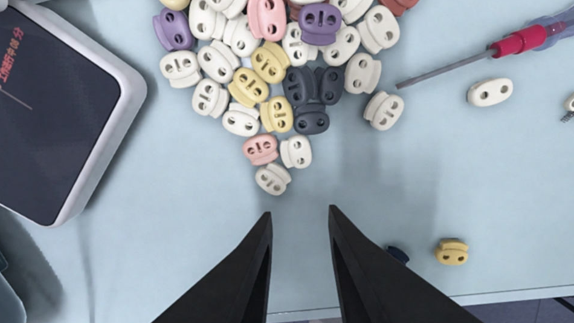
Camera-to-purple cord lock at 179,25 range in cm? The depth of the purple cord lock at 179,25 is 10.8 cm.
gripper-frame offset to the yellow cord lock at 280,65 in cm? The fingertips will meet the yellow cord lock at 280,65 after a gripper-frame move of 1.0 cm to the left, 6.8 cm up and 2.9 cm forward.
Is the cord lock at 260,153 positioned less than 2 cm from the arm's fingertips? No.
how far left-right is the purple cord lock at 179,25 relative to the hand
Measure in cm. The left/right displacement of the purple cord lock at 179,25 relative to the tool tip is 5.7 cm to the left.
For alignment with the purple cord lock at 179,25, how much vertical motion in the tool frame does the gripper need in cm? In the eye-in-hand camera, the up/down gap between the gripper's aim and the purple cord lock at 179,25 is 8.4 cm up.
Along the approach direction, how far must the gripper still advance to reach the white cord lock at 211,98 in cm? The approach-axis offset between the TCP and the white cord lock at 211,98 is 3.1 cm.
